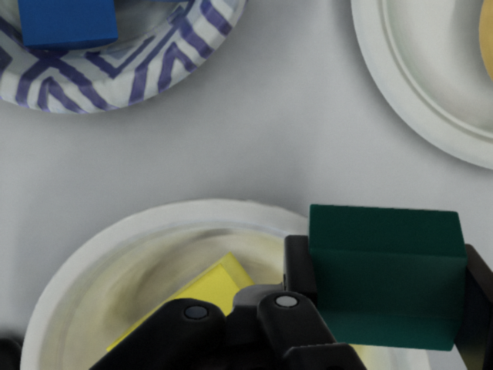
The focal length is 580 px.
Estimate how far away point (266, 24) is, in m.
0.25
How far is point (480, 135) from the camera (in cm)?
23.9
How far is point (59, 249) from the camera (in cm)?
27.3
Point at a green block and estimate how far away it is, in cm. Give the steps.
Location: (412, 301)
Edges: (382, 346), (389, 206)
Span in pixels = √((389 - 382)² + (346 - 206)²) = 140 px
Actual span ≈ 3.8 cm
Depth = focal length × actual span / span in pixels = 580 × 3.8 / 140 = 15.7 cm
